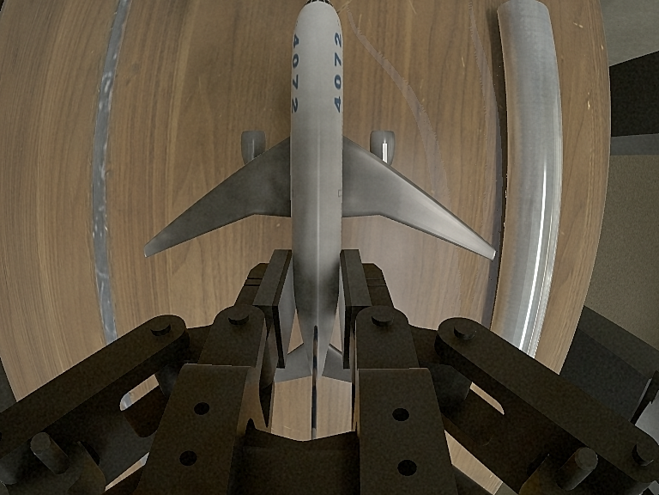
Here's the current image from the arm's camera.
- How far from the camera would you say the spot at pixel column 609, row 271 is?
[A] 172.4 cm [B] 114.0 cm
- [B]
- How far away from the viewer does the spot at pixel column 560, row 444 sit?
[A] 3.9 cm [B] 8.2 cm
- [A]
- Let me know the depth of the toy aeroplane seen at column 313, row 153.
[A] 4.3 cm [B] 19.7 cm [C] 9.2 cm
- [C]
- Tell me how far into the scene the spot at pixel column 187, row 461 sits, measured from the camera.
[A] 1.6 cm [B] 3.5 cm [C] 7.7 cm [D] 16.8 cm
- [B]
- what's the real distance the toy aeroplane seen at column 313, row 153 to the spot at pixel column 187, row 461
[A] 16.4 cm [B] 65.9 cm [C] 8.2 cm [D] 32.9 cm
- [C]
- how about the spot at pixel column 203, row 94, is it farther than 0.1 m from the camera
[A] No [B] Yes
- [B]
